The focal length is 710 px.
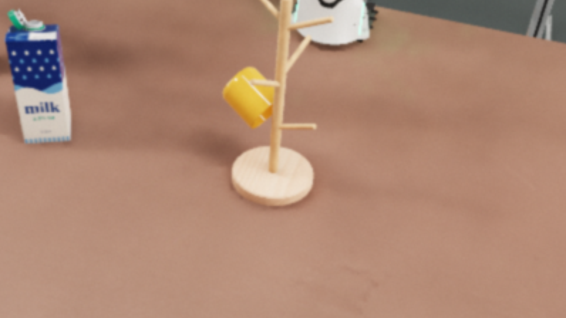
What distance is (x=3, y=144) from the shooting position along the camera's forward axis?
1212 mm

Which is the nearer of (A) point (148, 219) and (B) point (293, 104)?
(A) point (148, 219)

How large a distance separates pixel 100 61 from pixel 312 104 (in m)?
0.44

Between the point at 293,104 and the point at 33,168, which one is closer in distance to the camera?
the point at 33,168

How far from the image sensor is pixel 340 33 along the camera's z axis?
5.008ft

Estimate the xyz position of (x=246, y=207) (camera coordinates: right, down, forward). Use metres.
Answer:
(-0.057, 0.078, 1.129)

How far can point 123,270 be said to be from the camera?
1011mm

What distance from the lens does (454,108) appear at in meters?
1.40

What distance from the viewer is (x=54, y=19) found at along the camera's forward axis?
5.122 feet

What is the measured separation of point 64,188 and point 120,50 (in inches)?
17.20

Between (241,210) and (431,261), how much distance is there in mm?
307

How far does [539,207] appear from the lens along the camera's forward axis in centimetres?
117.7

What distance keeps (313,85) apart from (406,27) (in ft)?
1.20

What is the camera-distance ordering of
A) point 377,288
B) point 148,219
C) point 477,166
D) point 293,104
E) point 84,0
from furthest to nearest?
point 84,0 > point 293,104 > point 477,166 > point 148,219 > point 377,288

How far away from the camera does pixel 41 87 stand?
45.47 inches

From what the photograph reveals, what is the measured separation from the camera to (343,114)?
53.32 inches

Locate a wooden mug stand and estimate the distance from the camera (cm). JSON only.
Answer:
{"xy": [270, 183], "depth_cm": 114.6}

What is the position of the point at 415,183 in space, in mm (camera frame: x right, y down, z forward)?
(229, 43, 1205)
